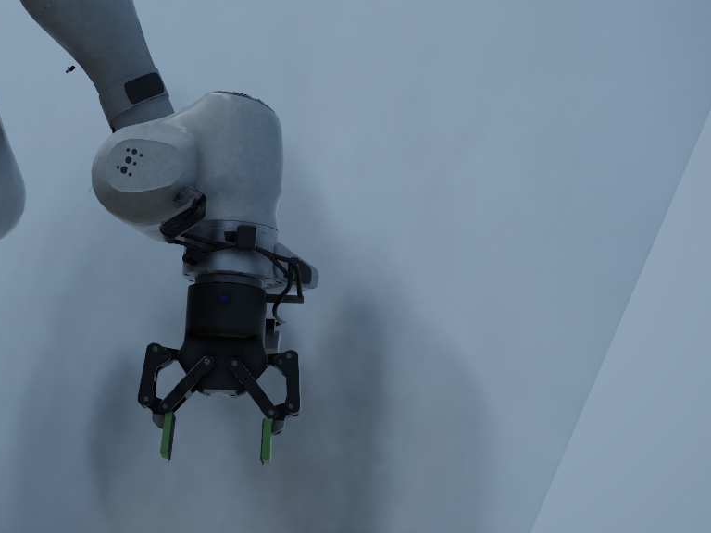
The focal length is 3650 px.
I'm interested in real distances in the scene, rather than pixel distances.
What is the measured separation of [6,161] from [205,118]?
37.5cm

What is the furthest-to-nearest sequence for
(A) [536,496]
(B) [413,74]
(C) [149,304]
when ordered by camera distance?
(C) [149,304] > (B) [413,74] > (A) [536,496]

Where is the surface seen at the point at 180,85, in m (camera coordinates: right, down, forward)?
(-0.183, -0.190, 3.824)

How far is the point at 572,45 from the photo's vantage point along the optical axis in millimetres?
3380

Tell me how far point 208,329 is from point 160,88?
0.299 m

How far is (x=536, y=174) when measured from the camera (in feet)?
11.093

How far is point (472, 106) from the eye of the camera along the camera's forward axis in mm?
3468

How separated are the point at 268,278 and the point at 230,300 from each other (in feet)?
0.156

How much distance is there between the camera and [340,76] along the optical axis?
11.902ft

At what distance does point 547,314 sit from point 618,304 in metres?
0.091

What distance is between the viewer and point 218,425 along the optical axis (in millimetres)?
3660

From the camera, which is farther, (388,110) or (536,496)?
(388,110)

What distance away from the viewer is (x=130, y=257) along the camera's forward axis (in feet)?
12.561

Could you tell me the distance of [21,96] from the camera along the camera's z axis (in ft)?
13.258

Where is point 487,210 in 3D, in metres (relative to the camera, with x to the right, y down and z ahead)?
(0.124, -0.053, 3.422)

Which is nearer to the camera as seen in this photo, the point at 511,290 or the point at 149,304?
the point at 511,290

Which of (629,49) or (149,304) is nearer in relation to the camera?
(629,49)

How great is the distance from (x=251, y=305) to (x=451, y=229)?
0.210m

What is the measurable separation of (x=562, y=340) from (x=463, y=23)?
0.368 meters

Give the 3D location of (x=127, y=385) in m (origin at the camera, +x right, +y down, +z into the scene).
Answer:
(-0.237, 0.123, 3.787)

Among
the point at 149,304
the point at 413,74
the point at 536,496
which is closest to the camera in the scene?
the point at 536,496

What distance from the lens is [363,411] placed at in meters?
3.496

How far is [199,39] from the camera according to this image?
3.816m
